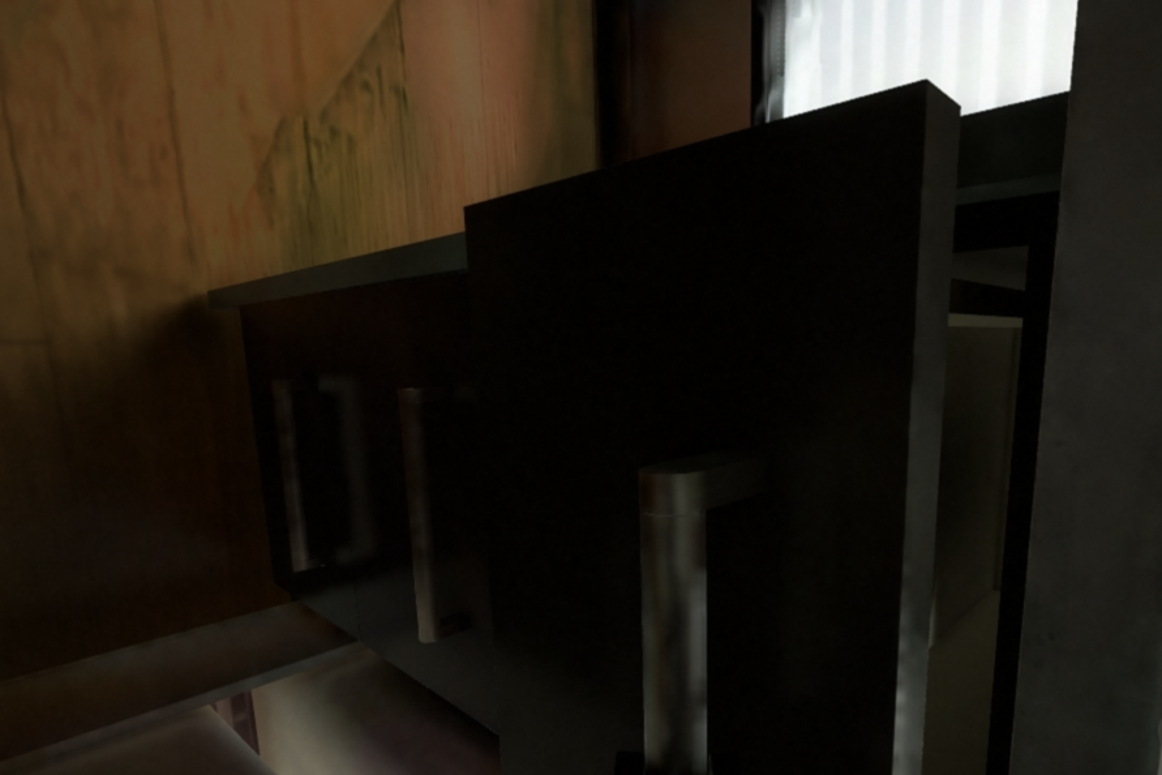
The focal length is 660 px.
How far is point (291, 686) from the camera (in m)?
0.64
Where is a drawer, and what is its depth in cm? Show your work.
Location: (299, 445)
Edges: (281, 299), (314, 610)
Apparent size = sqrt((314 - 281)^2 + (610 - 299)^2) = 313 px
Actual size: about 31.0 cm
Distance from the camera = focal length * actual size / apparent size = 660 * 31.0 / 313 = 65.4 cm
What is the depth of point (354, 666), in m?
0.64
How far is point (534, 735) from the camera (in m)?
0.24
